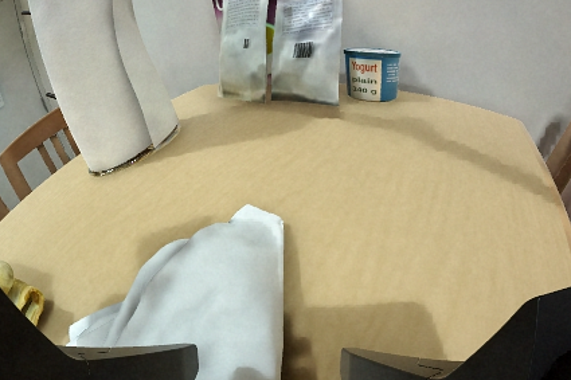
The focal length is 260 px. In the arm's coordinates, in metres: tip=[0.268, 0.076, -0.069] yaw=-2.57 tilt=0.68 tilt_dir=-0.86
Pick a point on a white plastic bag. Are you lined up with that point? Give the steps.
White plastic bag: pixel (308, 74)
Spot straight below the gripper: (274, 374)
Offset right in the image ≈ 0.036 m
Offset up in the image ≈ 0.375 m
Image right, in the arm's axes = (cos(yaw), sin(yaw)) = (cos(-2.57), sin(-2.57)) = (-0.841, -0.541)
Image up, in the arm's axes = (-sin(yaw), cos(yaw)) = (0.541, -0.841)
Move = offset right × image right + offset up × image up = 0.036 × (-0.841, -0.541) + 0.375 × (0.541, -0.841) = (0.173, -0.335) m
Target = tip + move = (0.268, 0.076) + (0.173, -0.335) = (0.441, -0.259) m
Distance to move = √(0.173² + (-0.335)²) = 0.377 m
Lined up (within 0.02 m)? 0.377 ≥ 0.02, so no
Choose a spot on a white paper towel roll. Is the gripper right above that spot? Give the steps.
White paper towel roll: pixel (104, 90)
Spot straight below the gripper: (274, 374)
Offset right in the image ≈ -0.207 m
Offset up in the image ≈ 0.252 m
Image right, in the arm's axes = (cos(yaw), sin(yaw)) = (cos(-2.57), sin(-2.57)) = (-0.841, -0.541)
Image up, in the arm's axes = (-sin(yaw), cos(yaw)) = (0.541, -0.841)
Move = offset right × image right + offset up × image up = -0.207 × (-0.841, -0.541) + 0.252 × (0.541, -0.841) = (0.310, -0.100) m
Target = tip + move = (0.268, 0.076) + (0.310, -0.100) = (0.578, -0.024) m
Distance to move = √(0.310² + (-0.100)²) = 0.326 m
Lined up (within 0.02 m)? 0.326 ≥ 0.02, so no
